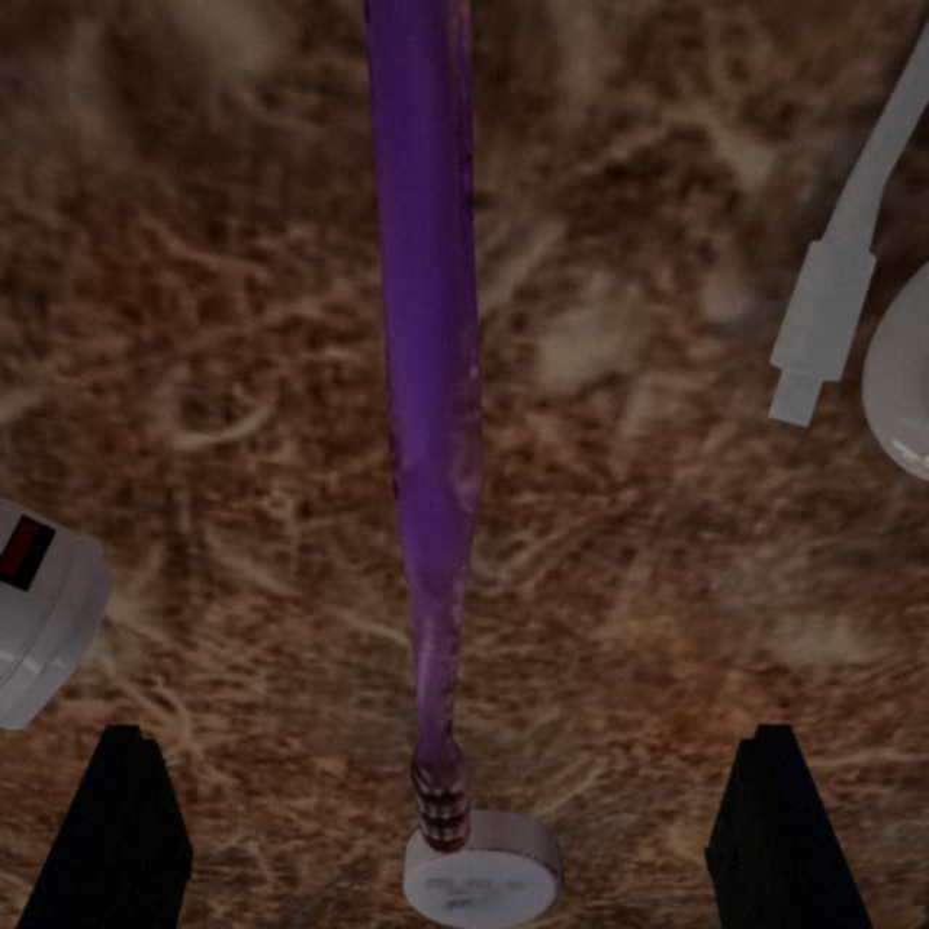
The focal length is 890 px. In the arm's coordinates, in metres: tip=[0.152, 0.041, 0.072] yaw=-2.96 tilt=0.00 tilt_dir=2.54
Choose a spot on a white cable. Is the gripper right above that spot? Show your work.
White cable: at (804, 357)
Going straight down, the gripper lands at: (452, 536)
Error right in the picture ≈ 0.046 m
Error up in the picture ≈ 0.039 m
Picture right, in the arm's axes = (cos(yaw), sin(yaw)) = (cos(-2.96), sin(-2.96)) = (-0.984, -0.181)
Picture up, in the arm's axes = (-sin(yaw), cos(yaw)) = (0.181, -0.984)
Move = error right * picture right + error up * picture up = 0.046 * (-0.984, -0.181) + 0.039 * (0.181, -0.984) = (-0.038, -0.047) m
Target = tip + move = (0.152, 0.041) + (-0.038, -0.047) = (0.114, -0.006) m
Length of the move = sqrt((-0.038)^2 + (-0.047)^2) = 0.060 m
Lined up (within 0.02 m)? 0.060 >= 0.02, so no
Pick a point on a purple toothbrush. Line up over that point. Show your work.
Purple toothbrush: at (436, 343)
Going straight down, the gripper lands at: (452, 536)
Error right in the picture ≈ -0.003 m
Error up in the picture ≈ 0.036 m
Picture right, in the arm's axes = (cos(yaw), sin(yaw)) = (cos(-2.96), sin(-2.96)) = (-0.984, -0.181)
Picture up, in the arm's axes = (-sin(yaw), cos(yaw)) = (0.181, -0.984)
Move = error right * picture right + error up * picture up = -0.003 * (-0.984, -0.181) + 0.036 * (0.181, -0.984) = (0.009, -0.035) m
Target = tip + move = (0.152, 0.041) + (0.009, -0.035) = (0.161, 0.006) m
Length of the move = sqrt(0.009^2 + (-0.035)^2) = 0.036 m
Already lined up (within 0.02 m)? 0.036 >= 0.02, so no
